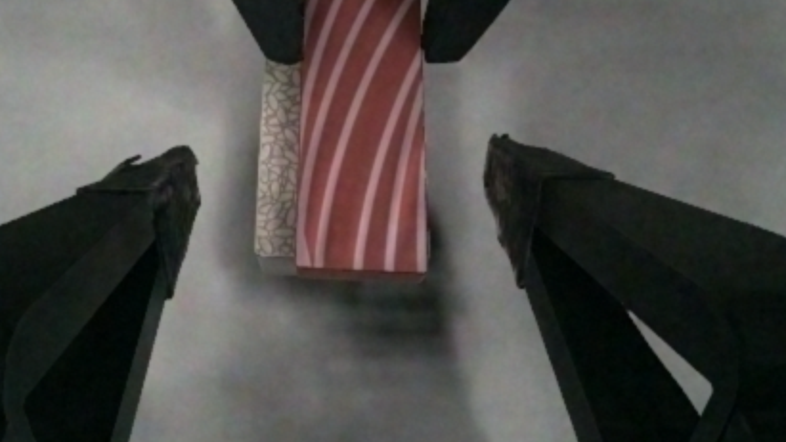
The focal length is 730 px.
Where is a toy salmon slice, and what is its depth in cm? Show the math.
Pixel: (370, 132)
Endpoints: (300, 104), (424, 104)
Size in the image = 424 - 300 = 124 px
Real size ≈ 2.5 cm
Distance = focal length × real size / size in the image = 730 × 2.5 / 124 = 14.7 cm
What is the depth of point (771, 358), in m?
0.072
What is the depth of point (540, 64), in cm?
18.4
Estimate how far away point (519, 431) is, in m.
0.158
